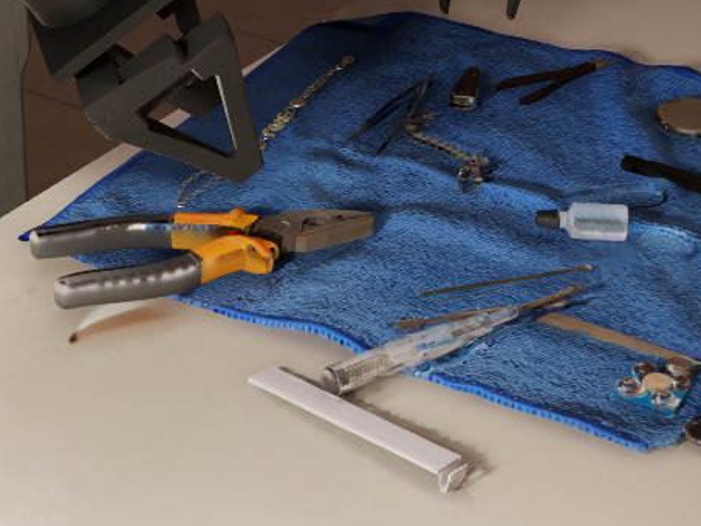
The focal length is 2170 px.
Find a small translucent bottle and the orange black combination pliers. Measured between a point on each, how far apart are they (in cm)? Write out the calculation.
Small translucent bottle: pixel (596, 222), depth ≈ 100.3 cm
Orange black combination pliers: pixel (203, 232), depth ≈ 98.9 cm
Difference in the image plane ≈ 18.1 cm
Depth difference = 100.3 − 98.9 = 1.4 cm
Distance = √(difference in the image plane² + depth difference²) = √(18.1² + 1.4²) = 18.2 cm
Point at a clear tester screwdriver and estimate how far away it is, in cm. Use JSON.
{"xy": [468, 328], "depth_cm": 92.3}
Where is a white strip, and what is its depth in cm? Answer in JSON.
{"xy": [347, 413], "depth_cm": 87.7}
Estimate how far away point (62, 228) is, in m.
0.98
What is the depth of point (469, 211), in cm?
103.5
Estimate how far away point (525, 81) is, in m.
1.15
